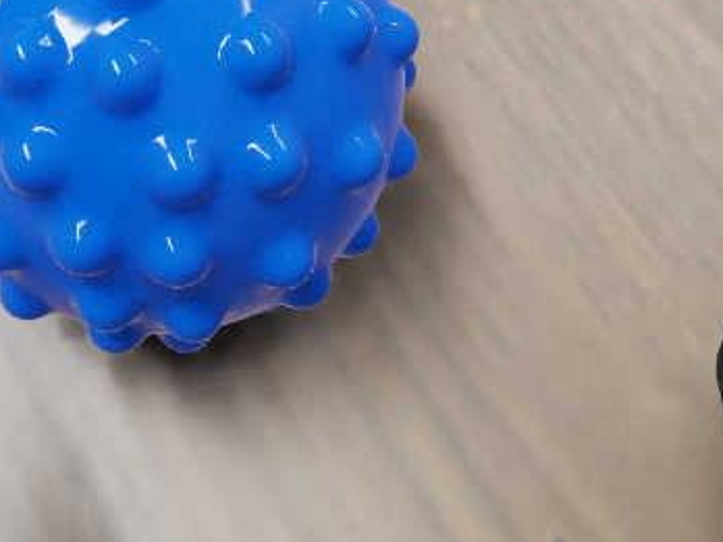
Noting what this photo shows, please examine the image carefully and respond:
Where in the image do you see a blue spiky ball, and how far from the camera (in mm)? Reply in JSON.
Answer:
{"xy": [221, 113], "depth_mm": 102}

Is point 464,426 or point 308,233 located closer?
point 308,233

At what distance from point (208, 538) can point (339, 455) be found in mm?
20

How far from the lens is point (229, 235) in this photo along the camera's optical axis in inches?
4.25

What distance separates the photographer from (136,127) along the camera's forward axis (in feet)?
0.329

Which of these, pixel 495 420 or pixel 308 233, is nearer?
pixel 308 233

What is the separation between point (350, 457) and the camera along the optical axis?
0.486 ft

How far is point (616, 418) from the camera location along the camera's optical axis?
0.153m

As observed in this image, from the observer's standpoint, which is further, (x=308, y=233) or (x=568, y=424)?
(x=568, y=424)

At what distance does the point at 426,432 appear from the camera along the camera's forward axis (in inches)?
5.91

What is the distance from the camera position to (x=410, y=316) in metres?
0.154

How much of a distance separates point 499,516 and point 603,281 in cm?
3.6

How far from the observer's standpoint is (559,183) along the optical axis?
0.161 m

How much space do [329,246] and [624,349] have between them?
0.055 metres

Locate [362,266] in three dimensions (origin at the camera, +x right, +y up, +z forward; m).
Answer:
(0.000, 0.001, 0.155)

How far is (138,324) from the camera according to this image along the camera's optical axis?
0.119 meters

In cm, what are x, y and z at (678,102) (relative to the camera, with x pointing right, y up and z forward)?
(4.7, 2.5, 16.6)

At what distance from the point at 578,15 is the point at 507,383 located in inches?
2.29
